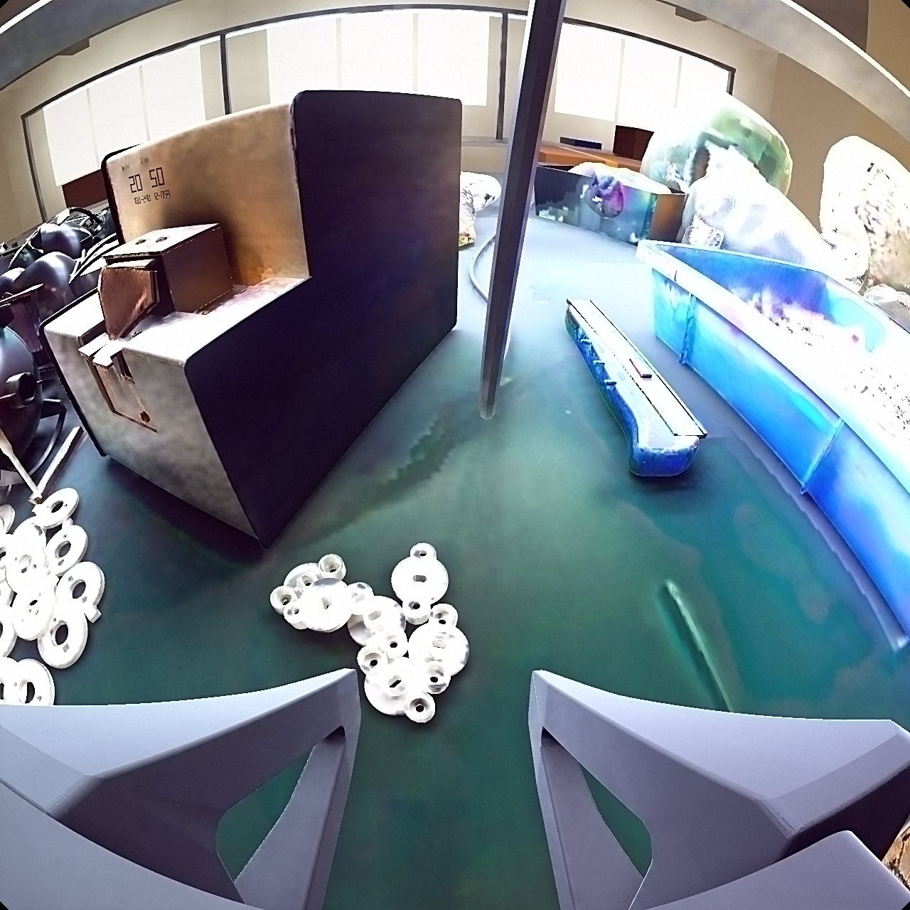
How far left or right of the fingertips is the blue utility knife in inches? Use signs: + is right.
4
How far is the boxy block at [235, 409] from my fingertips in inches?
4
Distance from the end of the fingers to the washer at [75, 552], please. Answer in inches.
7
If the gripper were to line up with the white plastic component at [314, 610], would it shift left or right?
left
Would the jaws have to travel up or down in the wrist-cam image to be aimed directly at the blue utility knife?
up
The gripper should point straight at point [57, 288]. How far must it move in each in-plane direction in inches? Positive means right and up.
-11, 6
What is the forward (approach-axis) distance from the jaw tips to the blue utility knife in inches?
5
